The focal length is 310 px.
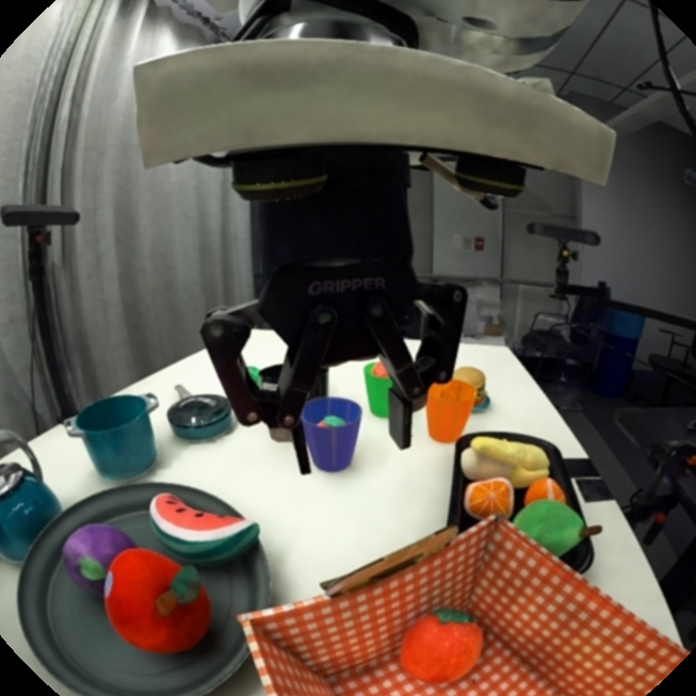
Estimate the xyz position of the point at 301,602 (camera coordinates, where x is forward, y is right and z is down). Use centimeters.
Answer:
(12.7, -2.5, 13.5)

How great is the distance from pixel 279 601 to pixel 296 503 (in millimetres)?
130

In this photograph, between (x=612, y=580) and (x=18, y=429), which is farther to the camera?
(x=18, y=429)

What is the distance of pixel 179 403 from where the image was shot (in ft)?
1.545

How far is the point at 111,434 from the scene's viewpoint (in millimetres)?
297

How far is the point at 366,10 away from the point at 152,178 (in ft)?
4.528

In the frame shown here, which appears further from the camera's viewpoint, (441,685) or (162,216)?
(162,216)

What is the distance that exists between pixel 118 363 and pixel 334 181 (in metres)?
1.336

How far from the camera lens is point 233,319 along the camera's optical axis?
5.30 inches

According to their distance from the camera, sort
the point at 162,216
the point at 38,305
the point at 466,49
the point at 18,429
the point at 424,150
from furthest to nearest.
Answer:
1. the point at 162,216
2. the point at 18,429
3. the point at 38,305
4. the point at 466,49
5. the point at 424,150

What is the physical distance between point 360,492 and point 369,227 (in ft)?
1.044

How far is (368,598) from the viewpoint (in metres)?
0.140

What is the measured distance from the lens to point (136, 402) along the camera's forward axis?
0.391 meters

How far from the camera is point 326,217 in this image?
110 millimetres

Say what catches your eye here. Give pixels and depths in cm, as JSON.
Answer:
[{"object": "teal pot", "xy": [102, 435], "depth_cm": 29.1}, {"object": "teal kettle", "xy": [37, 512], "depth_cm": 18.2}, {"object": "red plush apple", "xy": [174, 613], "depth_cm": 12.9}, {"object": "red watermelon slice", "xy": [209, 544], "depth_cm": 20.2}]

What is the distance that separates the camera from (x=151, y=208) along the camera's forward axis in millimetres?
1048

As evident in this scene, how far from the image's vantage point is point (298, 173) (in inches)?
2.28

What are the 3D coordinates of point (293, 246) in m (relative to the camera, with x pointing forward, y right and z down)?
(0.117, -0.021, -0.039)
